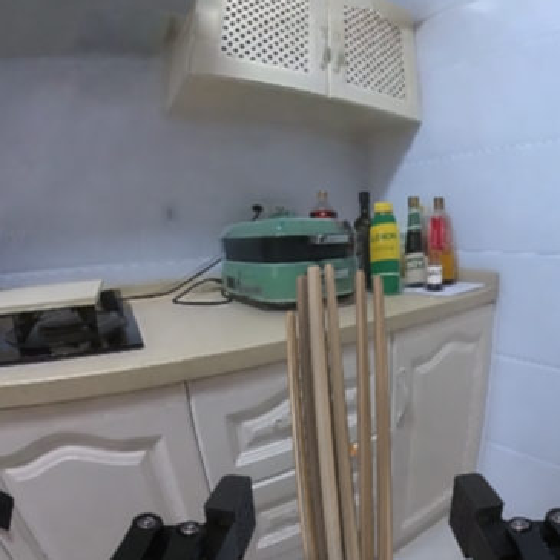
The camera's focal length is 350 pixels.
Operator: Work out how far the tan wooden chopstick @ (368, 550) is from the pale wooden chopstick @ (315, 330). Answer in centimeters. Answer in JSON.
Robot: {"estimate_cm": 10}
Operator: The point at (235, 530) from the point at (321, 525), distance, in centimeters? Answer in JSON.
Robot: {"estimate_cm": 7}
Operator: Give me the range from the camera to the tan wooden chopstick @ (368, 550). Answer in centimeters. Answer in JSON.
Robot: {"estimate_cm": 12}
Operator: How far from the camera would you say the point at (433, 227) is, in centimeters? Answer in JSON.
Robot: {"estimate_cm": 90}
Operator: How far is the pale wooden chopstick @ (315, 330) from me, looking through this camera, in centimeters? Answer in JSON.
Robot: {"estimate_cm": 15}
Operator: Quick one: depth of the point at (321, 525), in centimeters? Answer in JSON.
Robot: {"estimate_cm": 12}
